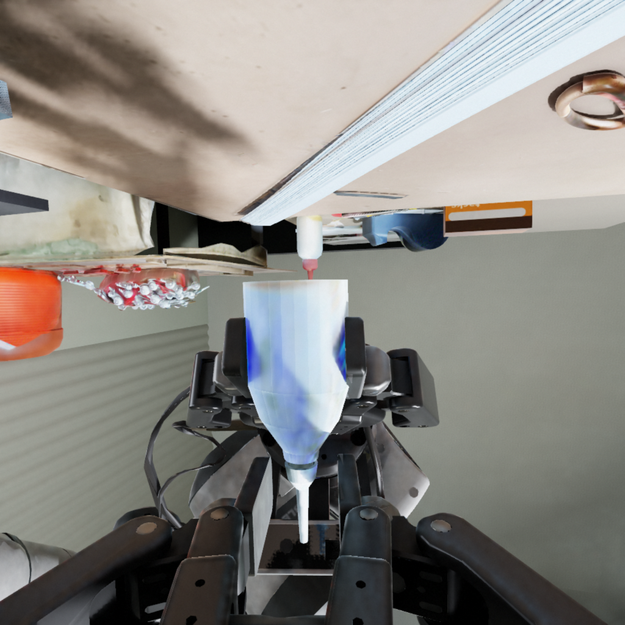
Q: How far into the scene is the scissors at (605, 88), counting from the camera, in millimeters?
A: 199 mm
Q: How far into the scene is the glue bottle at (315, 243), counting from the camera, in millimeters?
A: 791 mm
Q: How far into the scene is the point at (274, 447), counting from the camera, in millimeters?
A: 243 mm
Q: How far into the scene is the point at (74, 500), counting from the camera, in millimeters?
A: 1597 mm
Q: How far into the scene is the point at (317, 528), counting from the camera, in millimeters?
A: 243 mm
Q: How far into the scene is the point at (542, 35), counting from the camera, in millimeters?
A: 165 mm
